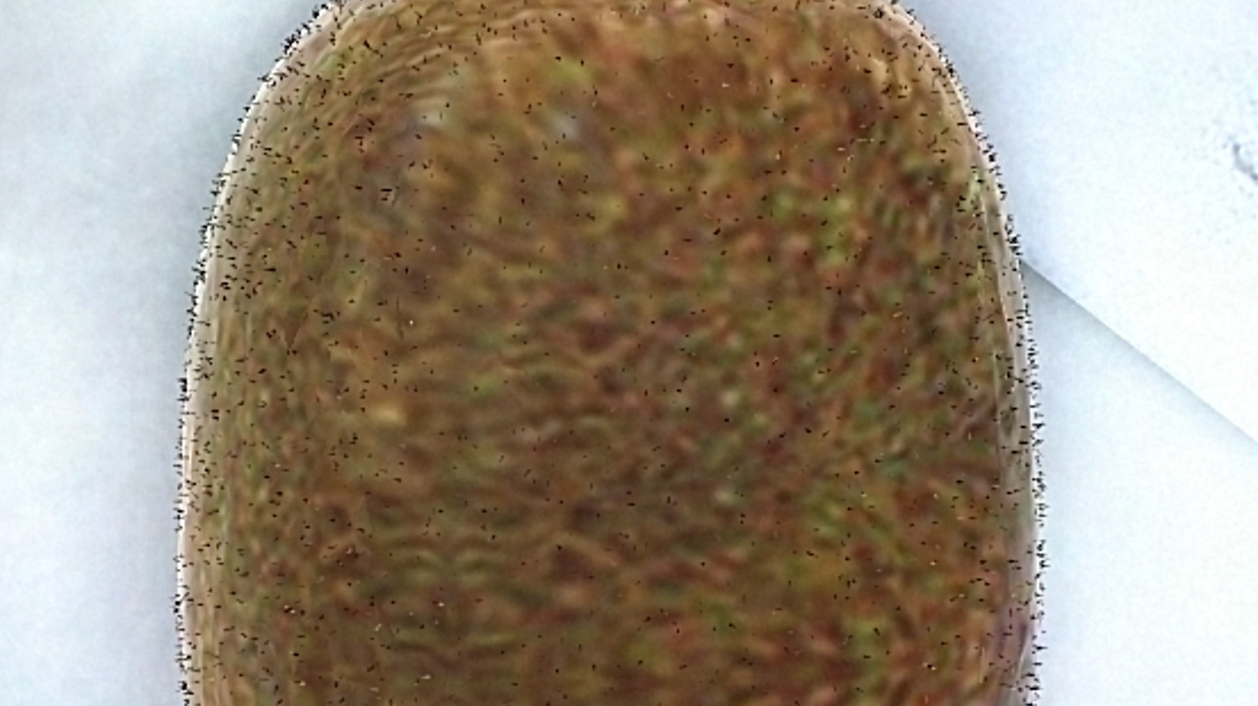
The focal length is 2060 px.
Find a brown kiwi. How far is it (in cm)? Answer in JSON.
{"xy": [534, 292], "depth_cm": 10.5}
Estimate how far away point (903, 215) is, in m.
0.11
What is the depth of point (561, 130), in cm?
10.7
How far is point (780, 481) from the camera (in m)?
0.10
